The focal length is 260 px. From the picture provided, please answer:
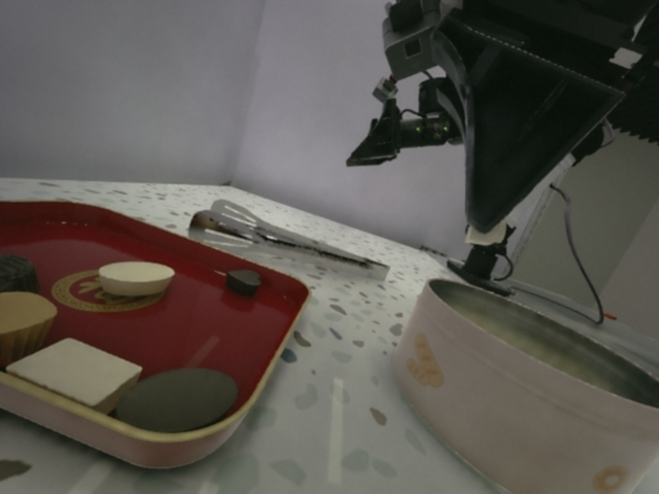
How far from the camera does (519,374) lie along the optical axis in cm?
11.9

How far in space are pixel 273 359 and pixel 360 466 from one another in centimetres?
5.9

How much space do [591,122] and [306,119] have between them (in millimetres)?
850

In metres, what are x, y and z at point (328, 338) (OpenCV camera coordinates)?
(0.000, 0.070, 0.202)

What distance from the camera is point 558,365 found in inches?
8.08

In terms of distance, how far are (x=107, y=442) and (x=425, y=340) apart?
14.9 centimetres

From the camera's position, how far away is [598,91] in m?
0.119

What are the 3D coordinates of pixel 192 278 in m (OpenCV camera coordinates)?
(-0.111, 0.025, 0.214)

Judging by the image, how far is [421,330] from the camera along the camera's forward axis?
0.541 ft

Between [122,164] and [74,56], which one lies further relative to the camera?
[122,164]

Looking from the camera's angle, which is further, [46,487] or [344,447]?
[344,447]

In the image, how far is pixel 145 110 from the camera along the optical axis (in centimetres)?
50.1

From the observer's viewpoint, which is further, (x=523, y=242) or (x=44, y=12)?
(x=523, y=242)

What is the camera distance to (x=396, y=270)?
50.2 cm

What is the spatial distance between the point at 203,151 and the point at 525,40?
0.761 metres

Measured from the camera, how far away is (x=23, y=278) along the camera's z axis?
13.4 centimetres

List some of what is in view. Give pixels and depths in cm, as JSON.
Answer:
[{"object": "white oval chocolate", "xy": [159, 278], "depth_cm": 17.3}, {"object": "pink round tin", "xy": [519, 390], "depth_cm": 11.9}, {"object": "dark chocolate", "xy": [235, 283], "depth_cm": 21.1}]

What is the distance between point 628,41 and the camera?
0.381ft
